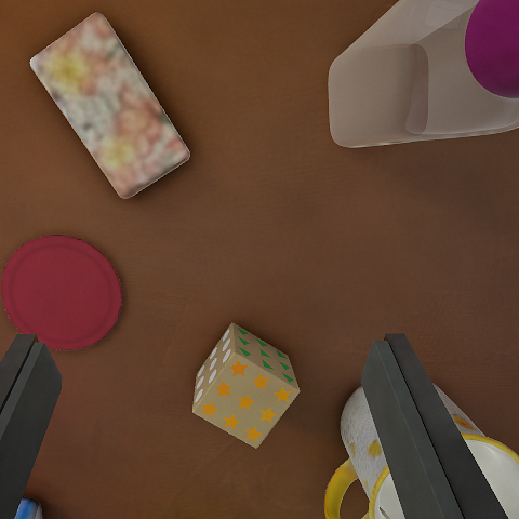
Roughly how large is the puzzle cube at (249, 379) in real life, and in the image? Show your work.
Actual size ≈ 7.1 cm
Edge pixels: (220, 427), (271, 345)
Size in pixels = sqrt((271 - 220)^2 + (427 - 345)^2) = 97 px
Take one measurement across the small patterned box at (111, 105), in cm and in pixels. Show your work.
Actual size ≈ 5.6 cm
Edge pixels: (75, 131), (146, 82)
Size in pixels = sqrt((146 - 75)^2 + (131 - 82)^2) = 86 px
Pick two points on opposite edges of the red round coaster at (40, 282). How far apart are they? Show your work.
Actual size ≈ 9.1 cm
Edge pixels: (7, 262), (116, 321)
Size in pixels = sqrt((116 - 7)^2 + (321 - 262)^2) = 124 px
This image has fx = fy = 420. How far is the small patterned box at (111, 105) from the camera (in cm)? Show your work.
Depth = focal length * actual size / size in pixels = 420 * 5.6 / 86 = 27.3 cm
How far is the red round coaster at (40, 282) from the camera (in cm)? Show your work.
Depth = focal length * actual size / size in pixels = 420 * 9.1 / 124 = 30.8 cm
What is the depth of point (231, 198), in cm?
30.0
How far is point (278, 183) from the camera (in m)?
0.298
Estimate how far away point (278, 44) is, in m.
0.277
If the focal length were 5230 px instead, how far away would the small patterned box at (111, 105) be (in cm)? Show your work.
Depth = focal length * actual size / size in pixels = 5230 * 5.6 / 86 = 340.6 cm
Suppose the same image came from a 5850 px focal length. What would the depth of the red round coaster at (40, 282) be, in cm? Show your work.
Depth = focal length * actual size / size in pixels = 5850 * 9.1 / 124 = 429.3 cm
